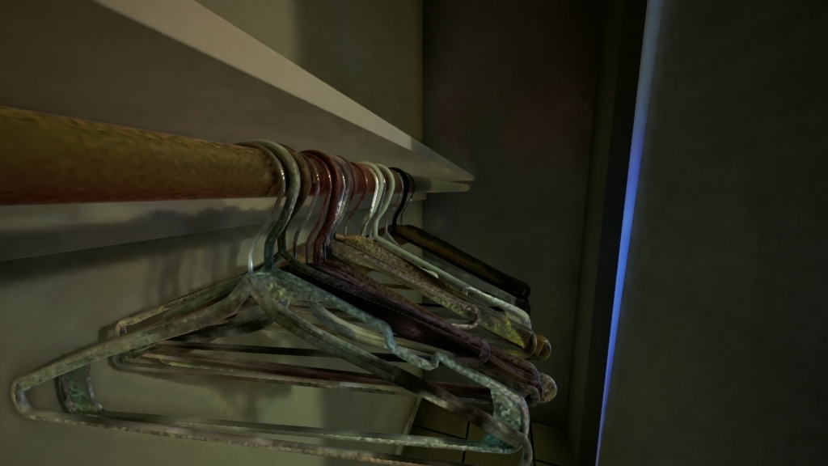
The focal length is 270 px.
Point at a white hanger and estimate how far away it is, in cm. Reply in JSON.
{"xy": [509, 311], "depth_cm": 32.3}
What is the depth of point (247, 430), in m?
0.232
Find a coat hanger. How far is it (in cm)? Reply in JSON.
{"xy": [509, 437], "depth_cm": 20.3}
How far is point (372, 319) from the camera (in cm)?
20.8
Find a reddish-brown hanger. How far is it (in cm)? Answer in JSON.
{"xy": [323, 230], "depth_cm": 25.4}
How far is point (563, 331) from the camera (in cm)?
132.0
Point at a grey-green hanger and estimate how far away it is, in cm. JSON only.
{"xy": [279, 286], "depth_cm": 21.1}
